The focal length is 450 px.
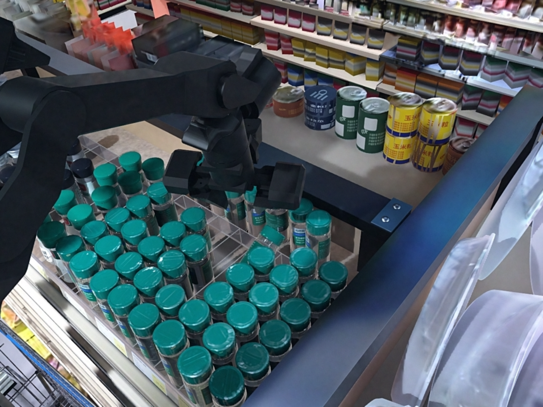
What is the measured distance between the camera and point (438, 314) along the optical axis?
1.965 feet

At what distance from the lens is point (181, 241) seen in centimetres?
70.0

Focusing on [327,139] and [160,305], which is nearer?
[160,305]

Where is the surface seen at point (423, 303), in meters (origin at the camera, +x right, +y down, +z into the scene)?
(0.317, 0.210, 0.943)

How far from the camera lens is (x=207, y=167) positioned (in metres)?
0.545

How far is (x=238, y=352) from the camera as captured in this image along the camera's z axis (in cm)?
55.4

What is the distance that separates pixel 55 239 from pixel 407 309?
563 mm

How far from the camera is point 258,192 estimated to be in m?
0.601

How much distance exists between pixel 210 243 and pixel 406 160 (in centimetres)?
50.1

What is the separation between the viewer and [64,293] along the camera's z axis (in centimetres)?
76.4

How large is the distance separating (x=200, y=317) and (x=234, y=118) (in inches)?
10.58

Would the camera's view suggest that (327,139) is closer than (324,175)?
No

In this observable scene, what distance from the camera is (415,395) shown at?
609mm

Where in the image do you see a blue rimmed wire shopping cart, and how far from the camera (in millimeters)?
[57, 378], 1645 millimeters

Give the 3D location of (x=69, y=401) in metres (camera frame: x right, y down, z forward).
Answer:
(-0.854, 0.836, 1.907)

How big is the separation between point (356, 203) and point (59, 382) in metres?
1.492

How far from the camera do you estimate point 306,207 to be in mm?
744
